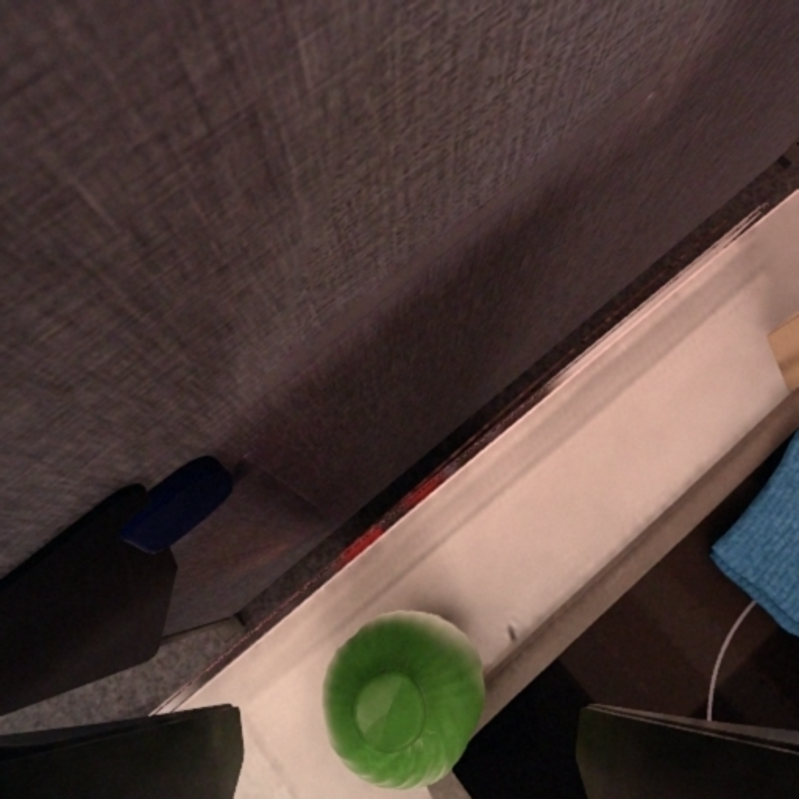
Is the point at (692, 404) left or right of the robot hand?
Right.
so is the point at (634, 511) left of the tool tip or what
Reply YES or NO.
NO.
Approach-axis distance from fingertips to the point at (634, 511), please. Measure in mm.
76 millimeters.
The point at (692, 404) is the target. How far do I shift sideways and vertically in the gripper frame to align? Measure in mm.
Right 86 millimeters, up 26 millimeters.
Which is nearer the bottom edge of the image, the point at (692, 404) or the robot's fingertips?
The robot's fingertips.
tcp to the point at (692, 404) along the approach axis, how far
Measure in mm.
94 millimeters.
